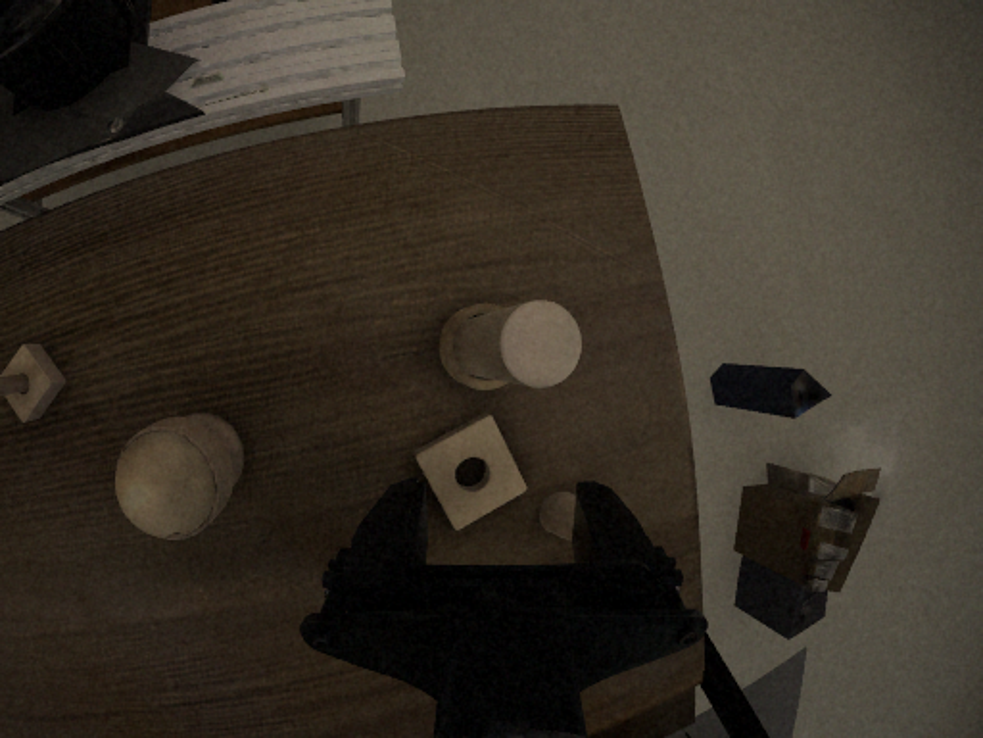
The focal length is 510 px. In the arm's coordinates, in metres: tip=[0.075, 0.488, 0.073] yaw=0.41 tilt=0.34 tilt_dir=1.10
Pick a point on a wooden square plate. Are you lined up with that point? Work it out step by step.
Wooden square plate: pixel (482, 500)
Spot straight below the gripper: (458, 462)
Offset right in the picture ≈ 0.013 m
Offset up in the picture ≈ -0.021 m
Picture right, in the arm's axes = (cos(yaw), sin(yaw)) = (cos(0.41), sin(0.41)) = (0.917, 0.399)
Picture up, in the arm's axes = (-sin(yaw), cos(yaw)) = (-0.399, 0.917)
Move = offset right × picture right + offset up × picture up = 0.013 × (0.917, 0.399) + (-0.021) × (-0.399, 0.917) = (0.020, -0.014) m
Goal = tip + move = (0.075, 0.488) + (0.020, -0.014) = (0.095, 0.474) m
Distance to move = √(0.020² + (-0.014)²) = 0.024 m
Lined up (within 0.02 m)? 0.024 ≥ 0.02, so no
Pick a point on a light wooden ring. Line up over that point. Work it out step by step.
Light wooden ring: pixel (461, 314)
Spot straight below the gripper: (458, 462)
Offset right in the picture ≈ 0.002 m
Offset up in the picture ≈ 0.071 m
Picture right, in the arm's axes = (cos(yaw), sin(yaw)) = (cos(0.41), sin(0.41)) = (0.917, 0.399)
Picture up, in the arm's axes = (-sin(yaw), cos(yaw)) = (-0.399, 0.917)
Move = offset right × picture right + offset up × picture up = 0.002 × (0.917, 0.399) + 0.071 × (-0.399, 0.917) = (-0.026, 0.066) m
Goal = tip + move = (0.075, 0.488) + (-0.026, 0.066) = (0.049, 0.554) m
Distance to move = √((-0.026)² + 0.066²) = 0.071 m
Lined up already (within 0.02 m)? 0.071 ≥ 0.02, so no
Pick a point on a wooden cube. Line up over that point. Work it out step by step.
Wooden cube: pixel (27, 406)
Spot straight below the gripper: (458, 462)
Offset right in the picture ≈ -0.226 m
Offset up in the picture ≈ 0.030 m
Picture right, in the arm's axes = (cos(yaw), sin(yaw)) = (cos(0.41), sin(0.41)) = (0.917, 0.399)
Picture up, in the arm's axes = (-sin(yaw), cos(yaw)) = (-0.399, 0.917)
Move = offset right × picture right + offset up × picture up = -0.226 × (0.917, 0.399) + 0.030 × (-0.399, 0.917) = (-0.219, -0.063) m
Goal = tip + move = (0.075, 0.488) + (-0.219, -0.063) = (-0.144, 0.425) m
Distance to move = √((-0.219)² + (-0.063)²) = 0.228 m
Lined up already (within 0.02 m)? 0.228 ≥ 0.02, so no
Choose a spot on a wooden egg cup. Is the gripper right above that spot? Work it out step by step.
Wooden egg cup: pixel (208, 439)
Spot straight below the gripper: (458, 462)
Offset right in the picture ≈ -0.111 m
Offset up in the picture ≈ 0.021 m
Picture right, in the arm's axes = (cos(yaw), sin(yaw)) = (cos(0.41), sin(0.41)) = (0.917, 0.399)
Picture up, in the arm's axes = (-sin(yaw), cos(yaw)) = (-0.399, 0.917)
Move = offset right × picture right + offset up × picture up = -0.111 × (0.917, 0.399) + 0.021 × (-0.399, 0.917) = (-0.110, -0.025) m
Goal = tip + move = (0.075, 0.488) + (-0.110, -0.025) = (-0.035, 0.463) m
Distance to move = √((-0.110)² + (-0.025)²) = 0.113 m
Lined up (within 0.02 m)? 0.113 ≥ 0.02, so no
